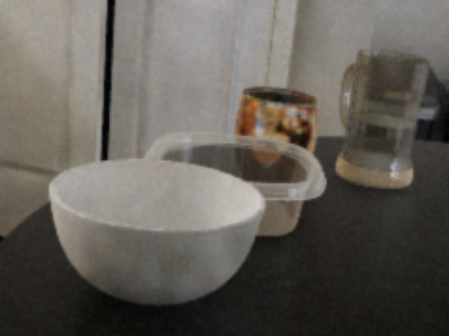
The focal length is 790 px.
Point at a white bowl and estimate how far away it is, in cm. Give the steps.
Position in the image: (185, 255)
Edges: (54, 225), (254, 239)
Size in pixels = √((254 - 54)² + (239 - 225)²) = 200 px
True size ≈ 14.3 cm
Distance = focal length × true size / size in pixels = 790 × 14.3 / 200 = 56.5 cm
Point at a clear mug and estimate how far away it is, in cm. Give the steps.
Position in the image: (383, 108)
Edges: (368, 186), (389, 51)
Size in pixels = √((389 - 368)² + (186 - 51)²) = 137 px
True size ≈ 17.4 cm
Distance = focal length × true size / size in pixels = 790 × 17.4 / 137 = 100.3 cm
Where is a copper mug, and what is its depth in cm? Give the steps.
Position in the image: (278, 114)
Edges: (237, 105), (316, 125)
Size in pixels = √((316 - 237)² + (125 - 105)²) = 81 px
True size ≈ 9.0 cm
Distance = focal length × true size / size in pixels = 790 × 9.0 / 81 = 87.8 cm
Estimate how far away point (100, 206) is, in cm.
65.7
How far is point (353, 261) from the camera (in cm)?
73.1
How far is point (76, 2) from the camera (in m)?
2.122
